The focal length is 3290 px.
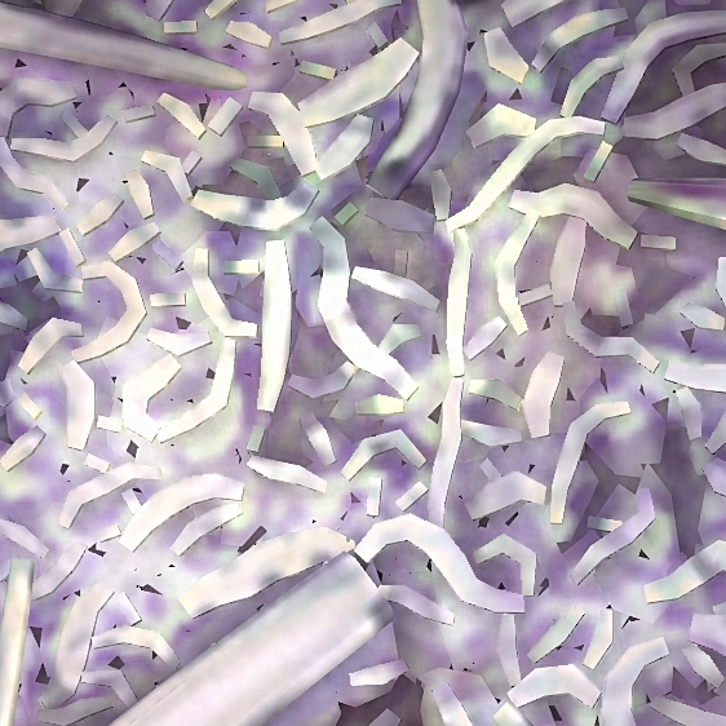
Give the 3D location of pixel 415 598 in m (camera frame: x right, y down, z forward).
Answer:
(0.010, 0.044, 0.609)

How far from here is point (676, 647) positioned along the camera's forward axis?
0.60 m

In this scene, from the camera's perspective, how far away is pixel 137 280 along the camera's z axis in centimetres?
62.7

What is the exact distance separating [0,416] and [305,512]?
60mm

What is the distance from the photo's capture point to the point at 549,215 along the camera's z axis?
622mm

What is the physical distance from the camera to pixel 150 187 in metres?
0.63

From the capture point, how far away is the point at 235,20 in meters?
0.64

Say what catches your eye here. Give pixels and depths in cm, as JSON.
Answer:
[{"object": "long wood shaving", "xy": [398, 168], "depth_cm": 62.1}]

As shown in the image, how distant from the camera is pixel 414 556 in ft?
2.02

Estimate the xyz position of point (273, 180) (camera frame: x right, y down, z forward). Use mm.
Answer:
(-17, -35, 622)

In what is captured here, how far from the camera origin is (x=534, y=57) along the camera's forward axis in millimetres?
626

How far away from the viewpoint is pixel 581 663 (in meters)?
0.61

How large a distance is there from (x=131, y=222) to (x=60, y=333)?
26mm

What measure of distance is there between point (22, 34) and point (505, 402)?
11.4 cm

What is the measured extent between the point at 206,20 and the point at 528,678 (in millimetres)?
142
